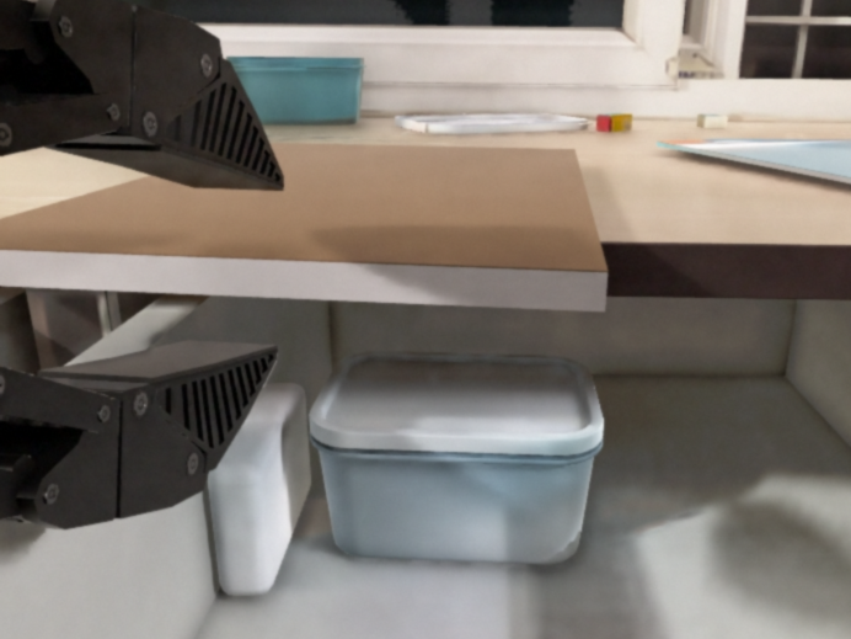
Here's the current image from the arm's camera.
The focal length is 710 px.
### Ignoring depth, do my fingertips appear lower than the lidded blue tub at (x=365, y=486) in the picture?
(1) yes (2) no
2

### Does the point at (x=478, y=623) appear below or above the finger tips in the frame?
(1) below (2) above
1

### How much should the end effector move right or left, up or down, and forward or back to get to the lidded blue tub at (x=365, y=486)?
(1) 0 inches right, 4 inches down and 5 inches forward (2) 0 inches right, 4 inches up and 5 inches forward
1

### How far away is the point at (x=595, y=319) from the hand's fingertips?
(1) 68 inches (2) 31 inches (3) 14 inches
3

